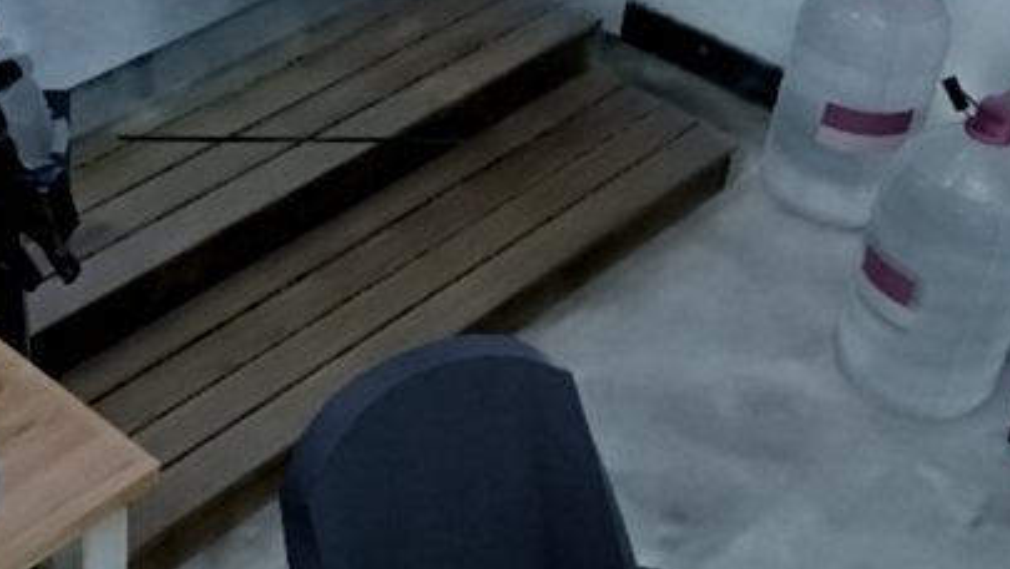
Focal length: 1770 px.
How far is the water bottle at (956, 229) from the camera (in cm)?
281.3
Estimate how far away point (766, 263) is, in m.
3.13
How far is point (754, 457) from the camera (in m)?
2.73
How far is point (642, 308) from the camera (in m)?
3.01
